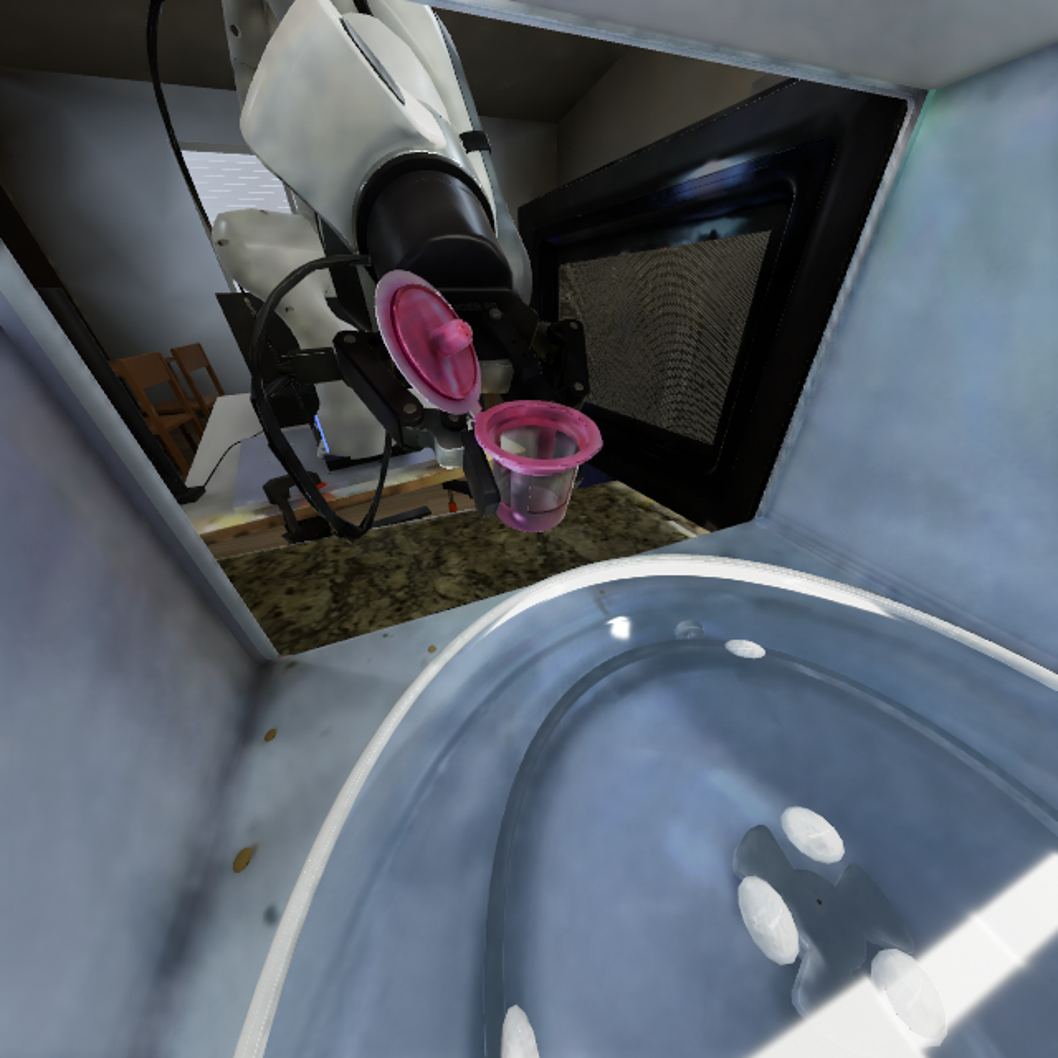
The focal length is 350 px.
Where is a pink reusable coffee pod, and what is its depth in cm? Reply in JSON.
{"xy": [526, 445], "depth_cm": 17.0}
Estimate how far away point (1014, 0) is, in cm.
9.7
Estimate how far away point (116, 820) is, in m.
0.086
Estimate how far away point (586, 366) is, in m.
0.194
